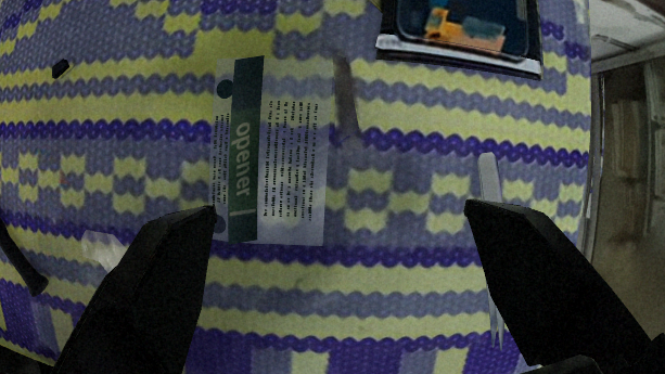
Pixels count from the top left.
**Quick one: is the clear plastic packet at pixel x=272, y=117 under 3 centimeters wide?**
No

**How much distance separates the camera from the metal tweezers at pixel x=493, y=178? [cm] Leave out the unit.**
15.9

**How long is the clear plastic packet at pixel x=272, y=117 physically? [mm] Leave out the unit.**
86

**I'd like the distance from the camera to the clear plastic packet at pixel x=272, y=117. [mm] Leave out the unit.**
151

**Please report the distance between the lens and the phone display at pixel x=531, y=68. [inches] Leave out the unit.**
5.9

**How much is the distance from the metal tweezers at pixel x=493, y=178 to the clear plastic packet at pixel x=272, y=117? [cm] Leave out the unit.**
11.2

